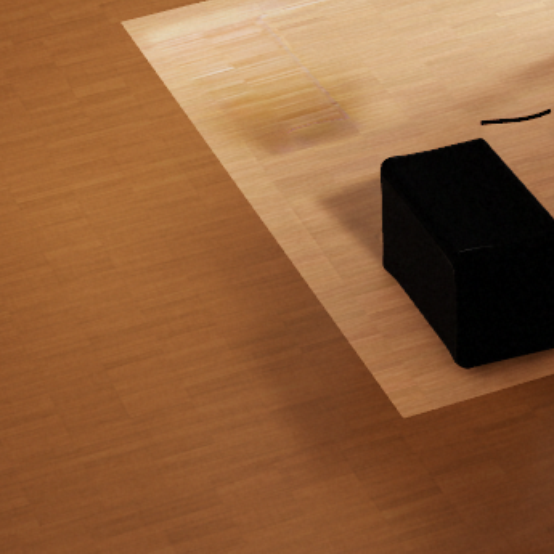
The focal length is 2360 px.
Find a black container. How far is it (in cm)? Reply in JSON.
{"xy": [503, 286], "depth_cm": 438.7}
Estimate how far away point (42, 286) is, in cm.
483.9
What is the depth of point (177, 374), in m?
4.557
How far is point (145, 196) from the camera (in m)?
5.081
